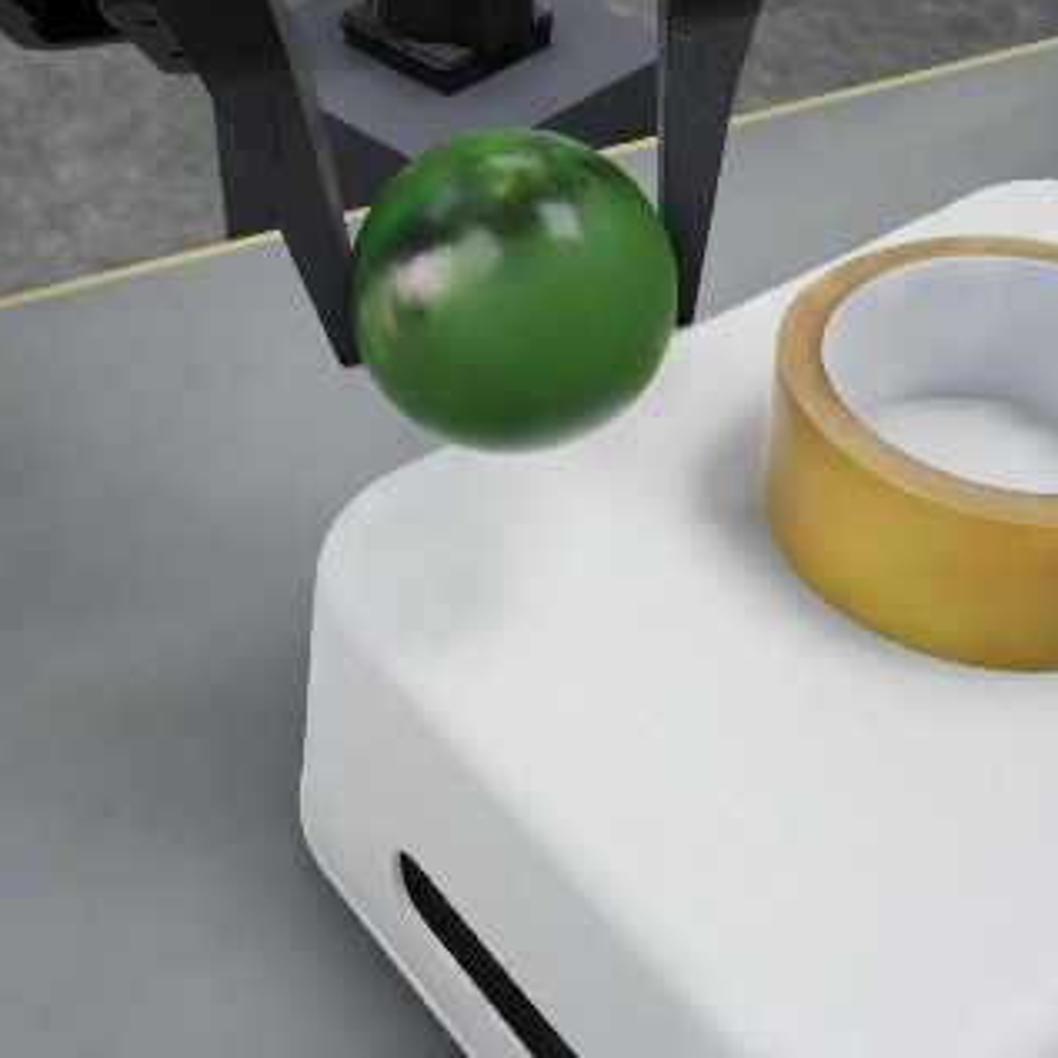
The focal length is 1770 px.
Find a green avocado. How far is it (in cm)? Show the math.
Position in the image: (525, 272)
Opposite edges: (513, 127), (513, 456)
Size in pixels = 456 - 127 = 329 px
Physical size ≈ 5.7 cm
Depth = focal length × physical size / size in pixels = 1770 × 5.7 / 329 = 30.7 cm
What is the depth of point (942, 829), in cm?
31.8
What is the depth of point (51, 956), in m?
0.406
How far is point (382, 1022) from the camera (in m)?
0.393
